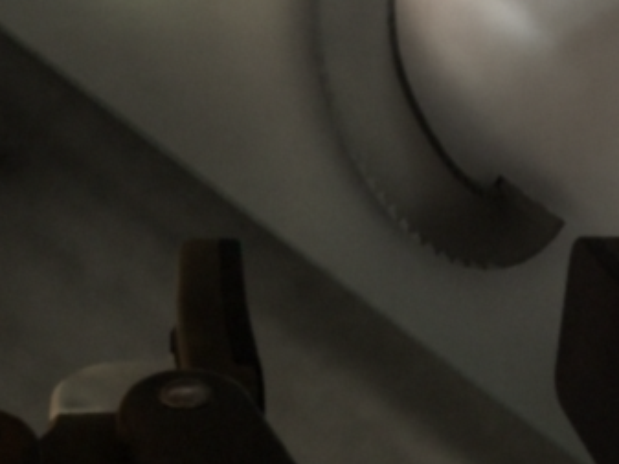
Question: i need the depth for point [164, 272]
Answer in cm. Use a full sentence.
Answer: The estimated depth of point [164, 272] from the camera is 103.7 centimeters.

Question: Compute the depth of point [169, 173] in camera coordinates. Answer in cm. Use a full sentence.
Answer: Relative to the camera, point [169, 173] sits at a depth of 102.0 centimeters.

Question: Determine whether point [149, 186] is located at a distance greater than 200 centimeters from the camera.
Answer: No

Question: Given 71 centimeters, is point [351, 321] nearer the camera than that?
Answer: No

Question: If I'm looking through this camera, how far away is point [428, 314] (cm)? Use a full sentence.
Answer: From the viewpoint of this photo, point [428, 314] is 27.7 centimeters away.

